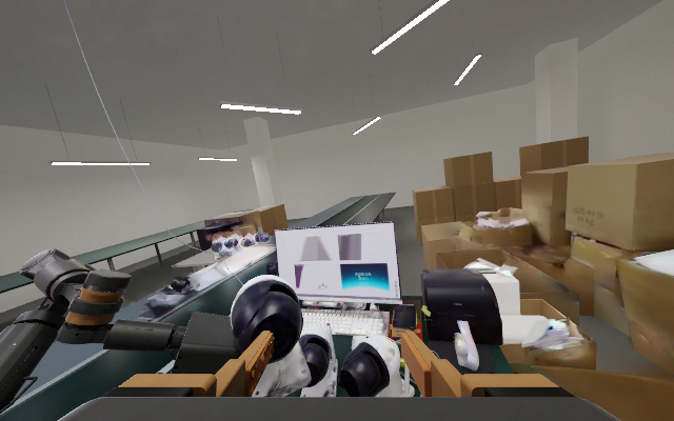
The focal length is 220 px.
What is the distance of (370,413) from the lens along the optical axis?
52 millimetres

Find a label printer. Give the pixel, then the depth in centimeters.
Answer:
[456,294], 76.9 centimeters

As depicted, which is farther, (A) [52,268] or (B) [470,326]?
(B) [470,326]

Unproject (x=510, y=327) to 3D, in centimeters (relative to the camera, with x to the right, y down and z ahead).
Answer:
(76.5, 51.9, 98.8)

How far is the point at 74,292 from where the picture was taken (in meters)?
0.353

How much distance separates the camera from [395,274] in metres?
0.870

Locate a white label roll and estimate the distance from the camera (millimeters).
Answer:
[464, 355], 726 millimeters

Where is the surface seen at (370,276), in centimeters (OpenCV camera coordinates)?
(13.4, 26.6, 90.3)

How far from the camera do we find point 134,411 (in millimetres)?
53

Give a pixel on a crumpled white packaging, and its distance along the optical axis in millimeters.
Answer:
(554,331), 909 millimeters

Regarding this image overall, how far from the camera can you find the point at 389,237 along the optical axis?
87.6cm

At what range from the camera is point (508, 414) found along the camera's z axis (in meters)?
0.052

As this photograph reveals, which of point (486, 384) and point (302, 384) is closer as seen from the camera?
point (486, 384)

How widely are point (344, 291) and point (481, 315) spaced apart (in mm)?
489

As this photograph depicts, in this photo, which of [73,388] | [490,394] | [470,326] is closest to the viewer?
[490,394]

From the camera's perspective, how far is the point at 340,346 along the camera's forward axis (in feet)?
2.787

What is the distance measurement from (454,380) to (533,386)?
0.077 ft

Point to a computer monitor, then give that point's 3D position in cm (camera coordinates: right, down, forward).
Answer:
(341, 254), at (2.0, 18.4, 94.2)

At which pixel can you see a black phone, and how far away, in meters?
(401, 319), 0.835 meters

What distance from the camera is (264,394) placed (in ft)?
1.220

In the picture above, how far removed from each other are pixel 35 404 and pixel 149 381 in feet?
4.717

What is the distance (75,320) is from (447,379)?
48.4 centimetres
